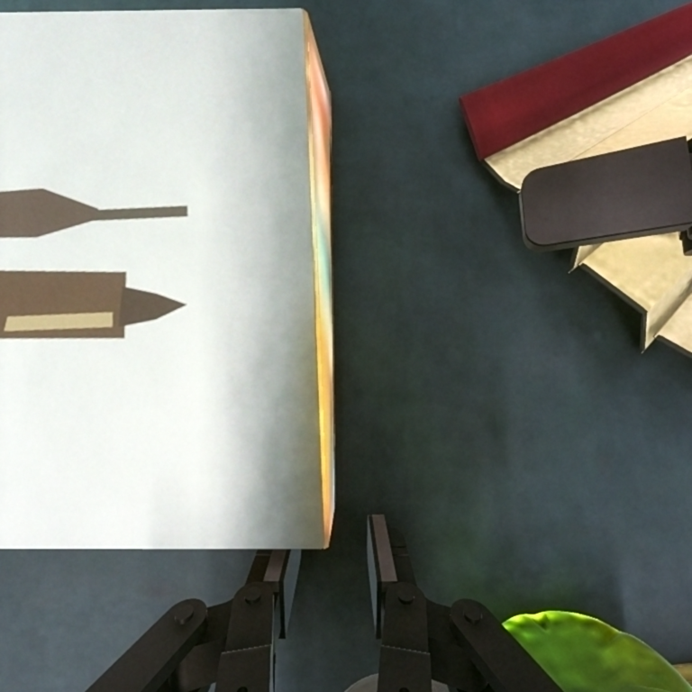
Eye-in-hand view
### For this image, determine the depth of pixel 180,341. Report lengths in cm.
12.9 cm

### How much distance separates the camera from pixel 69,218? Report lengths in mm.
134 mm

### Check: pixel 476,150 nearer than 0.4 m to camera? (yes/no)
Yes

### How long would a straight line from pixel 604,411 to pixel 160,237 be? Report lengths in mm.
203 mm

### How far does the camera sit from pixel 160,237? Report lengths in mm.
133 mm

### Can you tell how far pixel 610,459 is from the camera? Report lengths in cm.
16.6 cm

